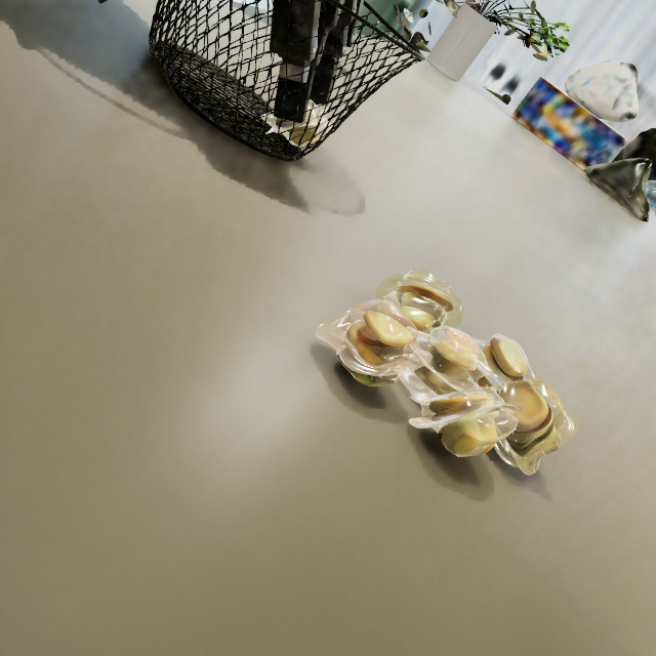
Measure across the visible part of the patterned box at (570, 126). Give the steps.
Actual span ~ 10.0 cm
Edge pixels: (554, 148), (584, 108)
Span in pixels = sqrt((584 - 554)**2 + (148 - 108)**2) = 50 px
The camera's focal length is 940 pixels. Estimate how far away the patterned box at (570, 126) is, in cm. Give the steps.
Depth = focal length * actual span / span in pixels = 940 * 10.0 / 50 = 188.0 cm
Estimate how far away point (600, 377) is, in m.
0.682
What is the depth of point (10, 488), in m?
0.240
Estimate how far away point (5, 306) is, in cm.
30.4
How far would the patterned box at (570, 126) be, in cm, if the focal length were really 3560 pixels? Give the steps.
Depth = focal length * actual span / span in pixels = 3560 * 10.0 / 50 = 712.0 cm
